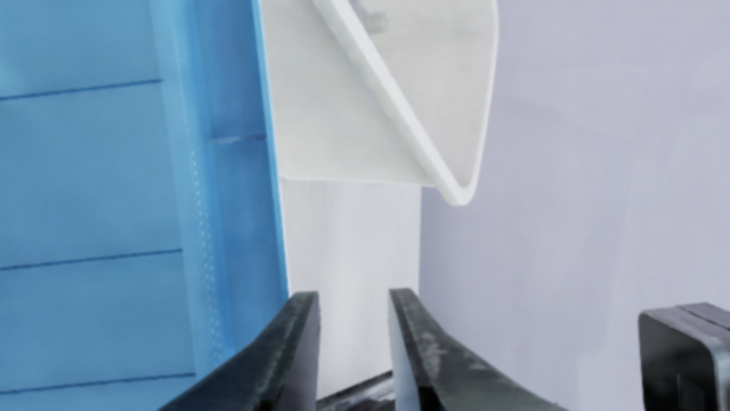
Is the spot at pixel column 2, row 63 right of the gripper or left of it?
My answer: left.
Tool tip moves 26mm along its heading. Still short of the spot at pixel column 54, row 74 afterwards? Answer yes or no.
yes
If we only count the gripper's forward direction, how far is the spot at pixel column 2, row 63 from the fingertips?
57mm in the pointing direction.
